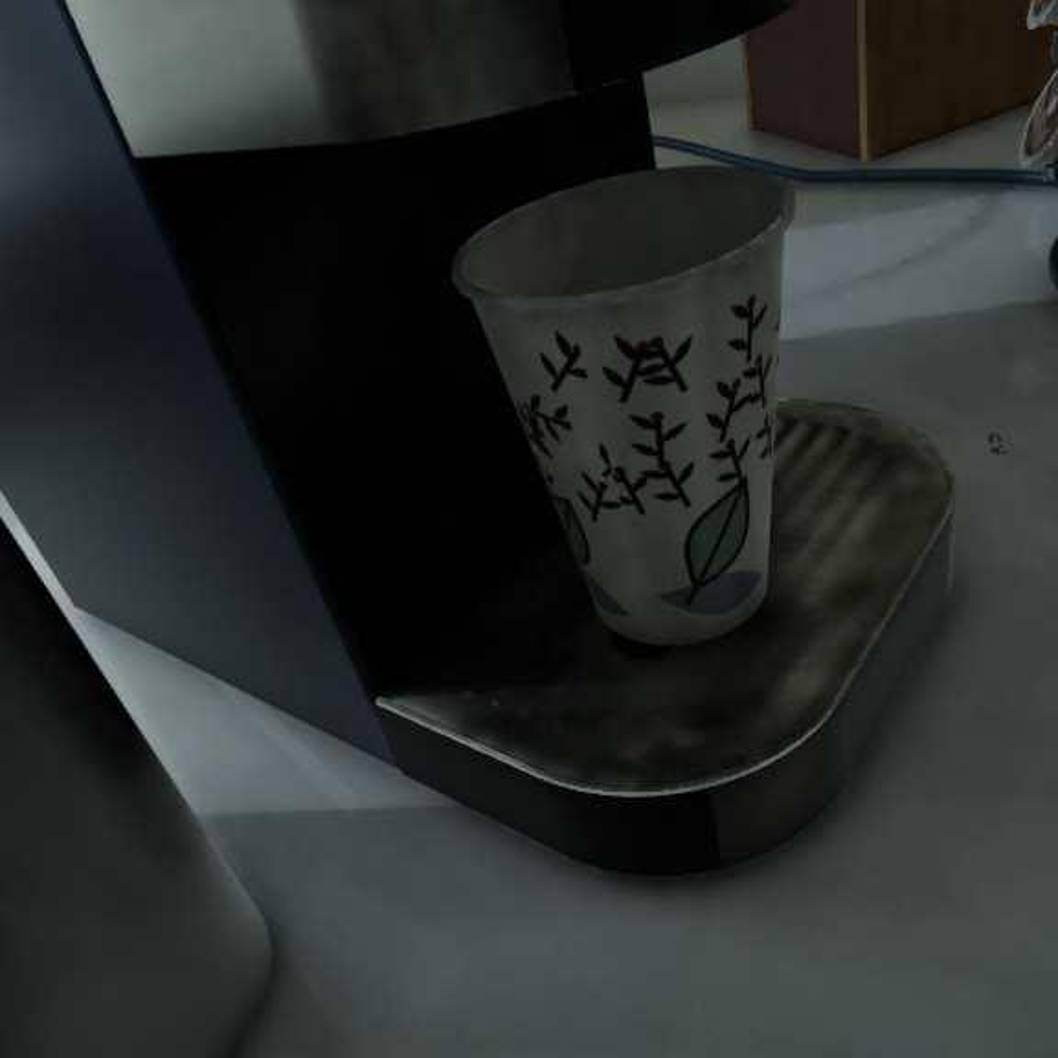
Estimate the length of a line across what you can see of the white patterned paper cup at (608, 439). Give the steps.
Physical size ~ 12.5 cm
Edge pixels: (595, 607), (629, 172)
Size in the image = sqrt((629 - 595)**2 + (607 - 172)**2) = 436 px
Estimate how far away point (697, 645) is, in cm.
28.2
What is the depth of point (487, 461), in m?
0.32
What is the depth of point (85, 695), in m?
0.21
